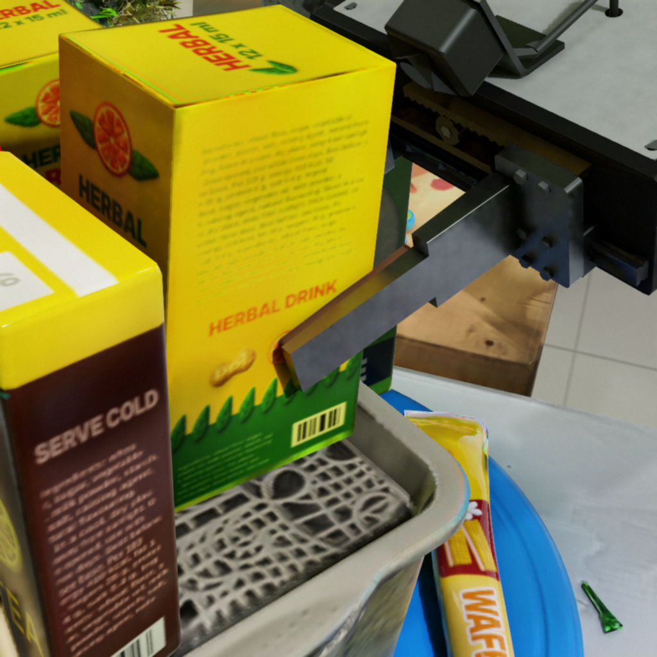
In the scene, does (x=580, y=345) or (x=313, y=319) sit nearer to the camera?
(x=313, y=319)

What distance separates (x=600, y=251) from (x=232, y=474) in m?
0.120

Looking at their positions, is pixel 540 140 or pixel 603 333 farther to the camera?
pixel 603 333

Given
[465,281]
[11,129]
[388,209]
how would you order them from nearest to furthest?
[465,281] < [11,129] < [388,209]

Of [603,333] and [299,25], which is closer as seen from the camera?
[299,25]

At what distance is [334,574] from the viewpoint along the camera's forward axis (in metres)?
0.282

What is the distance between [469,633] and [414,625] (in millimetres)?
32

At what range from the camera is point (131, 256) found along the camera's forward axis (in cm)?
19.9

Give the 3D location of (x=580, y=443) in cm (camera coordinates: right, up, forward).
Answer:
(14.6, -6.6, 59.2)

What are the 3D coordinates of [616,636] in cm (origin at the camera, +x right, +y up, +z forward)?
(13.7, -14.6, 48.4)

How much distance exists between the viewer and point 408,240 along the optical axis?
2.365ft

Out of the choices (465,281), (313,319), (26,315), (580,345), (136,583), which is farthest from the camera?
(580,345)

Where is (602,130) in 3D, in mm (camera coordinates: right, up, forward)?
(74, 53, 275)

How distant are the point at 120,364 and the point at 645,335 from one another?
186.3 cm

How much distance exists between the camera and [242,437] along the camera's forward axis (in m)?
0.277

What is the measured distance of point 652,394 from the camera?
5.930 feet

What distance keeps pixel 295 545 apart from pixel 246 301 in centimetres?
9.1

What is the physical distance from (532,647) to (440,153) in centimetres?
20.2

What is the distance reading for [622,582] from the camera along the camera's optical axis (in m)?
0.510

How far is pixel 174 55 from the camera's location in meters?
0.233

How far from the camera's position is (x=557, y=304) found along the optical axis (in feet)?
6.624

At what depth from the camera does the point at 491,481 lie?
0.476 meters
